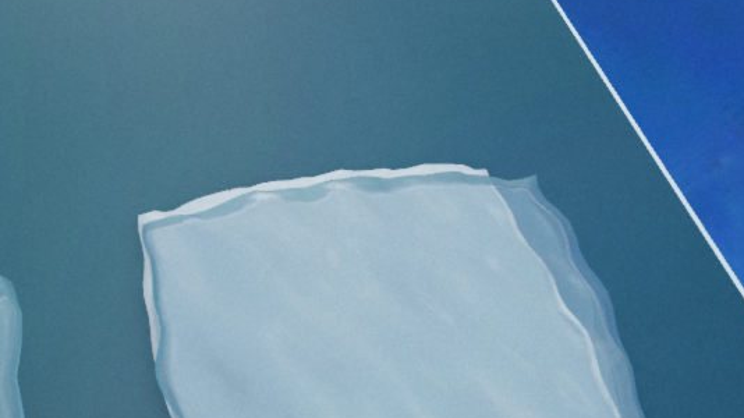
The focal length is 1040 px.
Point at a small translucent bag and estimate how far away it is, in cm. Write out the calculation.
Position in the image: (397, 389)
Edge pixels: (157, 379), (624, 348)
Size in pixels = sqrt((624 - 157)^2 + (379 - 348)^2) = 468 px
True size: about 16.4 cm
Depth = focal length * true size / size in pixels = 1040 * 16.4 / 468 = 36.4 cm
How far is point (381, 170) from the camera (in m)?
0.446
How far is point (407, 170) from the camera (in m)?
0.445
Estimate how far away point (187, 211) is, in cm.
43.3
